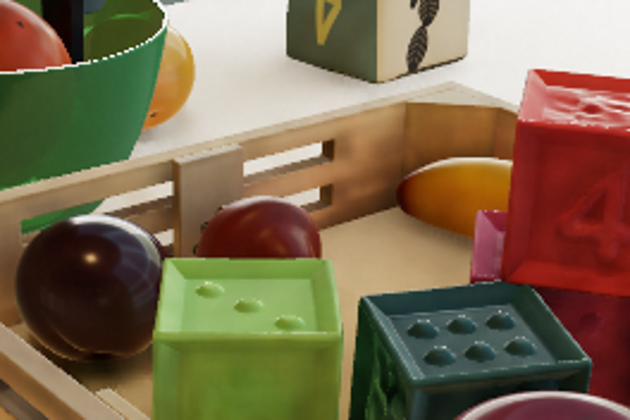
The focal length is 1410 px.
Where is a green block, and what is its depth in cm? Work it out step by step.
Position in the image: (235, 337)
Edge pixels: (152, 375), (341, 375)
Size in pixels = 341 − 152 = 189 px
Real size ≈ 5.4 cm
Distance = focal length × real size ÷ size in pixels = 1410 × 5.4 ÷ 189 = 40.3 cm
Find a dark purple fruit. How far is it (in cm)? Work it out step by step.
Position in the image: (70, 280)
Edge pixels: (73, 360), (101, 215)
Size in pixels = √((101 − 73)² + (360 − 215)²) = 148 px
Real size ≈ 5.0 cm
Distance = focal length × real size ÷ size in pixels = 1410 × 5.0 ÷ 148 = 47.6 cm
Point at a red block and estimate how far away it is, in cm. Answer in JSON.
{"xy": [564, 189], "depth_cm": 42.7}
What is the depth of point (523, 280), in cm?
43.7
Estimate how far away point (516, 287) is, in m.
0.438
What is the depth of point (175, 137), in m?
0.706
